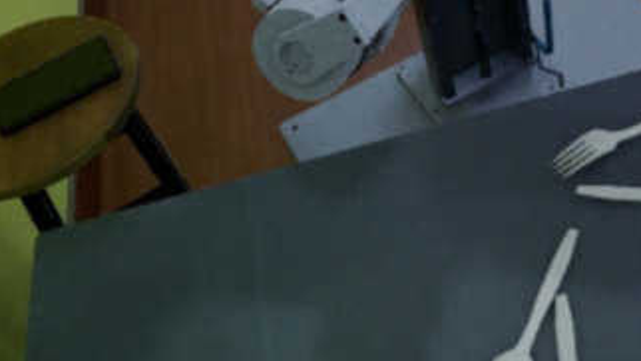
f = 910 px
Q1. Would you say the dark rectangular block at 74,64 sits under 50 cm away from the camera?
A1. no

Q2. Would you say the surface at 446,146 sits under 60 cm away from the camera?
A2. no

Q3. Would you say the surface at 148,240 sits under 200 cm away from the camera?
A3. yes

Q4. Would you say the stool at 34,156 sits under 40 cm away from the camera?
A4. no

Q5. Would you say the white plastic fork at 612,138 sits under 47 cm away from the camera?
A5. no

Q6. Would you say the surface at 538,24 sits under 200 cm away from the camera?
A6. yes

